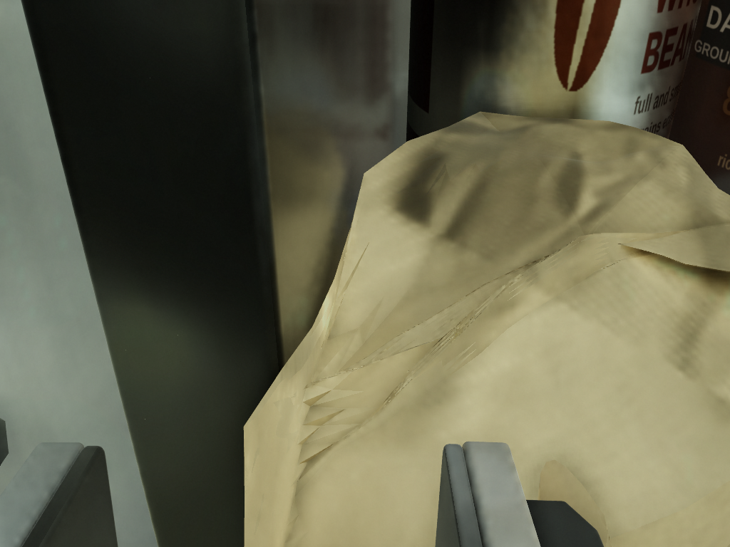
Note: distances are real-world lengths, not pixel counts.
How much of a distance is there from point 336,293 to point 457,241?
1.13 inches

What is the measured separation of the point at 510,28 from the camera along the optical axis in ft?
0.686

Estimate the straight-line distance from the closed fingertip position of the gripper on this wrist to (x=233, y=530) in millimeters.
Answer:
60

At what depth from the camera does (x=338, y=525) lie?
0.118 meters

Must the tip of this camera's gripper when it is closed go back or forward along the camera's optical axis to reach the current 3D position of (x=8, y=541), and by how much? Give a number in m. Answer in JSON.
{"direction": "back", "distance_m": 0.020}

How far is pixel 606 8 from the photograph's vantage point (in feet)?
0.662

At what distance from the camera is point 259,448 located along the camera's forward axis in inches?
3.63

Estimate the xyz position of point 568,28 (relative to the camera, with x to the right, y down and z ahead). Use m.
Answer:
(0.056, -0.067, 0.205)

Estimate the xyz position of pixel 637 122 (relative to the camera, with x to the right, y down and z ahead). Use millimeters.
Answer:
(82, -46, 225)

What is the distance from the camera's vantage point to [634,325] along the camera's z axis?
14.1cm

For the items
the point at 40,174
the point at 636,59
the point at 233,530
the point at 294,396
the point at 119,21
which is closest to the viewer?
the point at 119,21

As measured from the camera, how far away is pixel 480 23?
0.213 meters

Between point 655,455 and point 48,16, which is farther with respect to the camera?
point 655,455

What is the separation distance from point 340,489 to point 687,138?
0.197 meters

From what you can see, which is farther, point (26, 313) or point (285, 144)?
point (26, 313)

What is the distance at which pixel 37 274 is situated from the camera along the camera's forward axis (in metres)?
0.182

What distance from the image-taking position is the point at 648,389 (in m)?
0.134

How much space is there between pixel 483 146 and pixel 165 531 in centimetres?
11.6

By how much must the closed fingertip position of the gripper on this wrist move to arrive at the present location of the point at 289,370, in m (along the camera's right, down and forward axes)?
(-0.001, -0.013, 0.024)

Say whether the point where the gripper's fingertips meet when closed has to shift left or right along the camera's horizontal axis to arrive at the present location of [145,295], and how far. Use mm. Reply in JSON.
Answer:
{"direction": "left", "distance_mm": 23}

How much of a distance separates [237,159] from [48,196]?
9.7 centimetres

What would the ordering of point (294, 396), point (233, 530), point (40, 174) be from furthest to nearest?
1. point (40, 174)
2. point (233, 530)
3. point (294, 396)

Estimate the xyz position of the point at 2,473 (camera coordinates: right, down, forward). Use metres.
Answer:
(-0.105, 0.058, 0.216)

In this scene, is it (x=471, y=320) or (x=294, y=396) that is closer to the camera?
(x=294, y=396)

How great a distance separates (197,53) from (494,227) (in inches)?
3.35

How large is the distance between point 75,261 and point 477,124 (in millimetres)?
112

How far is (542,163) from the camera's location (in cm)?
17.8
